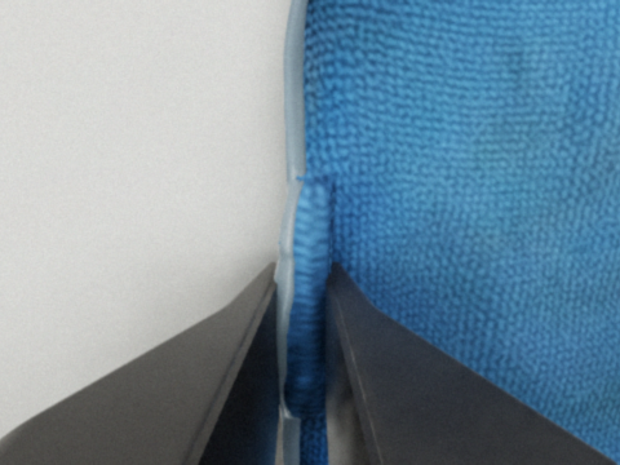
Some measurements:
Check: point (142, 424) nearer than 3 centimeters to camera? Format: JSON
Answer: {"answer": false}
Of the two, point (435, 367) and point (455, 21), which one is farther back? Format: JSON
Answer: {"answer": "point (455, 21)"}
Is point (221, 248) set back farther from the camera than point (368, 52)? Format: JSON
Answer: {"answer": true}
